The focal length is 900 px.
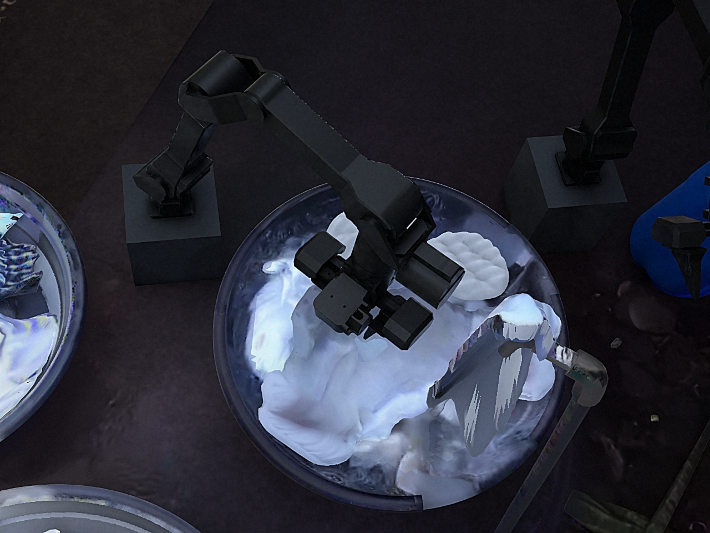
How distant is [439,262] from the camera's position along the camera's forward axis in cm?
101.5

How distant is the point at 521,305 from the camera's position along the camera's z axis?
33.72 inches

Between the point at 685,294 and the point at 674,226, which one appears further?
the point at 685,294

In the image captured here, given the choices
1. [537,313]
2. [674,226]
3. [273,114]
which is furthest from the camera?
[674,226]

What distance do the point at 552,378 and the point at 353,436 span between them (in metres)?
0.28

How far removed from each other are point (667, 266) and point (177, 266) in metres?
0.84

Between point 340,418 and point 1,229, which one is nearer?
point 340,418

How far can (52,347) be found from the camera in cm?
125.8

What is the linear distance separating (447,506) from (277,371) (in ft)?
0.91

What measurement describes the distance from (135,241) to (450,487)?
1.916ft

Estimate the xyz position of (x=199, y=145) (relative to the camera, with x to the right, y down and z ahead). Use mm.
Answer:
(-201, -157, 1171)

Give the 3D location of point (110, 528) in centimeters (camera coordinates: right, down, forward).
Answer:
(-30.8, 33.0, 113.6)

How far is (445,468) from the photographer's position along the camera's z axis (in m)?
1.20

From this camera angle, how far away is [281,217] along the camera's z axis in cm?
132.4

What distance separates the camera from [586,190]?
58.94 inches

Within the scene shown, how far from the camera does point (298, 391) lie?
1.17 m

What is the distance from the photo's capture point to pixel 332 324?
3.543 feet
